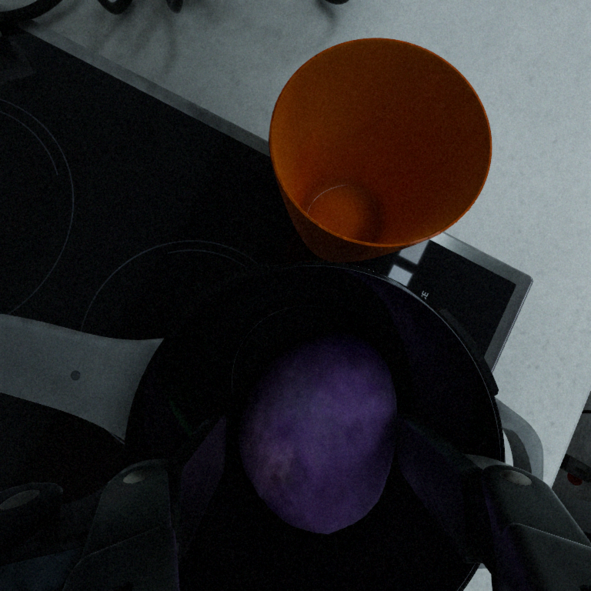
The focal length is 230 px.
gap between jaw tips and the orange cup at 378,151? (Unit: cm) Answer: 14.5 cm
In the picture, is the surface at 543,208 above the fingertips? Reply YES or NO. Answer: YES
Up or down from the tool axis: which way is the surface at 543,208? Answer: up
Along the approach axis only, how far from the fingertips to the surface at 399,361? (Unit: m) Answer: 0.020 m
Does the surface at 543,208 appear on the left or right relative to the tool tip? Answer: right
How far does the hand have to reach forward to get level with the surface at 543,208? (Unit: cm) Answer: 5.0 cm
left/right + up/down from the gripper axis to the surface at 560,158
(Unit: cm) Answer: right: 18.9 cm, up: 16.8 cm
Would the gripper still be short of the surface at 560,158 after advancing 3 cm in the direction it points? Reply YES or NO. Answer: YES
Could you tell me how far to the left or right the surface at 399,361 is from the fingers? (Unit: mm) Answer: right: 49 mm
